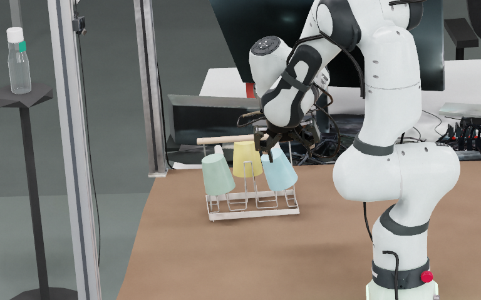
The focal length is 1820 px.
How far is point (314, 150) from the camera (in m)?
4.74
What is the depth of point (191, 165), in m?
4.84
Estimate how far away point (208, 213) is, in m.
4.43
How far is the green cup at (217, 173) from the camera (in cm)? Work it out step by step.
Actual size: about 10.1 cm
Edges: (214, 153), (221, 194)
Size in the image = sqrt((221 - 214)^2 + (194 - 153)^2) = 42 px
Depth = focal length * actual size / size in the image = 1820 * 10.1 / 42 = 437.7 cm
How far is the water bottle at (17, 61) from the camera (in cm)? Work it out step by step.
Actual size: about 20.4 cm
Edges: (13, 26), (22, 93)
Size in the image = sqrt((22 - 13)^2 + (93 - 26)^2) = 68 px
Depth = focal length * actual size / size in the image = 1820 * 20.4 / 68 = 546.0 cm
